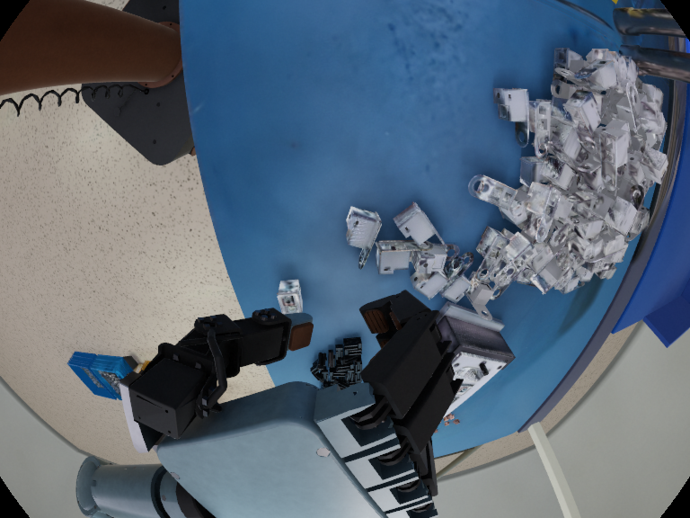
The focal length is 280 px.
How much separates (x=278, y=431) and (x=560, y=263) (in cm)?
26.0

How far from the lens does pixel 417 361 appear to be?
0.110 m

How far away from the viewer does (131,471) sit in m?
0.109

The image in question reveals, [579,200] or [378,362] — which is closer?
[378,362]

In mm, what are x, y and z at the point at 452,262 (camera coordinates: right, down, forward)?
(95, 3, 237)

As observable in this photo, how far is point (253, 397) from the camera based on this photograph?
0.110m

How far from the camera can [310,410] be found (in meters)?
0.096

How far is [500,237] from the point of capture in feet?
0.688

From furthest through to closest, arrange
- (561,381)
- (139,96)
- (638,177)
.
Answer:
(139,96) → (561,381) → (638,177)

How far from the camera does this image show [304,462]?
89mm

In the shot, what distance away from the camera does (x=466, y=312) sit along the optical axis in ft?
0.868

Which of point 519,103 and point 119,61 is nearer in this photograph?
point 519,103

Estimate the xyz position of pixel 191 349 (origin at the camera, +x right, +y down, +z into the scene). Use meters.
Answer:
(-0.074, 0.043, 0.117)

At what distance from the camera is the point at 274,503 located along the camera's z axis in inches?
3.63

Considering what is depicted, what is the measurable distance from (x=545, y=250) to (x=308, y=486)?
0.796ft

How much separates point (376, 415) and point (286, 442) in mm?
36

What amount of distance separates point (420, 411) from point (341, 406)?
0.123ft
